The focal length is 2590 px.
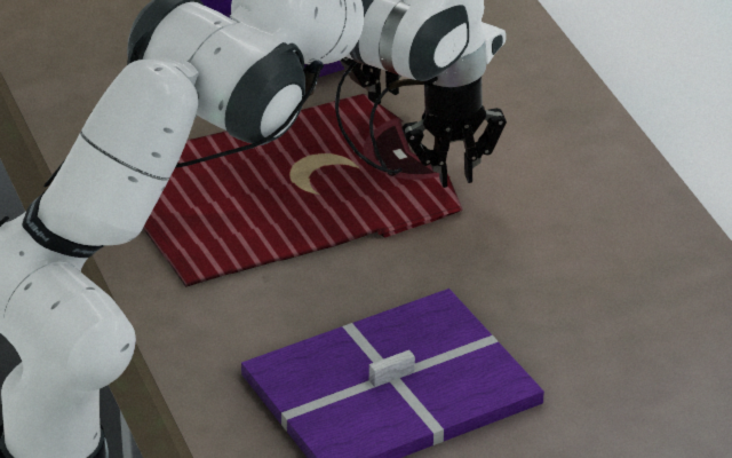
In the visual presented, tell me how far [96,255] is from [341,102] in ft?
1.51

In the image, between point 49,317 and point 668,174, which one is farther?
point 668,174

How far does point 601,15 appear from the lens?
381.4 centimetres

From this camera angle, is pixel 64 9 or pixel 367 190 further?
pixel 64 9

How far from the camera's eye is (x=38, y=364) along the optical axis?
2823mm

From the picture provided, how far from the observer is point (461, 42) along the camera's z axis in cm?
321.9

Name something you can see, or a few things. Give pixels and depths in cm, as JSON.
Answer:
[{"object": "lid", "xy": [375, 378], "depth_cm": 311.9}]

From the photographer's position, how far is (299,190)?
3.46m

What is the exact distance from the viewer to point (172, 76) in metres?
2.81

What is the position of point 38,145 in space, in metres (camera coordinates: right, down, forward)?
(-0.449, -0.114, 3.545)

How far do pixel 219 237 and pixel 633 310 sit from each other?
54.8cm

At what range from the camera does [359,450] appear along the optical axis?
3.04m

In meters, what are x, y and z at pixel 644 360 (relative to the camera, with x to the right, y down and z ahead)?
(0.345, 0.162, 3.201)

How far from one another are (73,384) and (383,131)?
887 millimetres

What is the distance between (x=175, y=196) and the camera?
3.45 m

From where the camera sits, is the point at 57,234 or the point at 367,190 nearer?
the point at 57,234

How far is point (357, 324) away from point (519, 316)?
0.21m

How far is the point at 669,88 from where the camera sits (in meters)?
3.67
